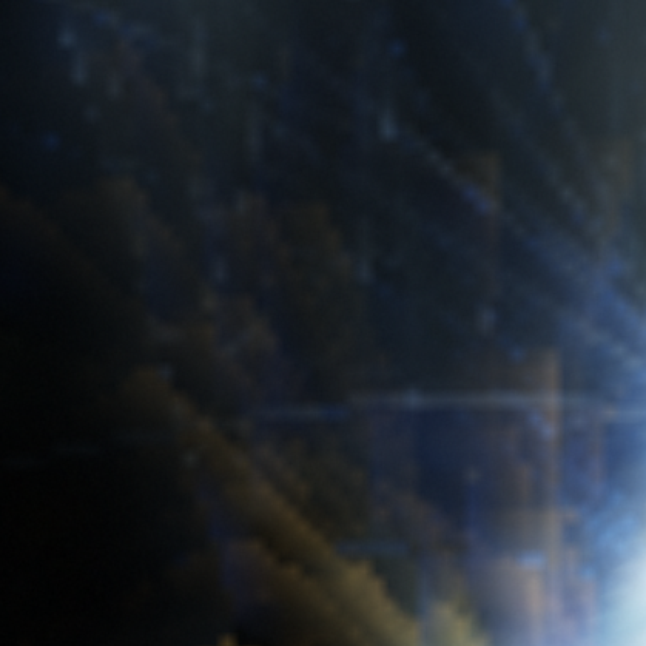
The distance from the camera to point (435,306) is 0.474 m.
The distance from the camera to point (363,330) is 0.470 m.
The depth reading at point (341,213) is 0.410 m.
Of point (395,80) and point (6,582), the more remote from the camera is point (6,582).
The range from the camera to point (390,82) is 0.370 m.
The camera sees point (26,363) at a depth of 0.413 m.
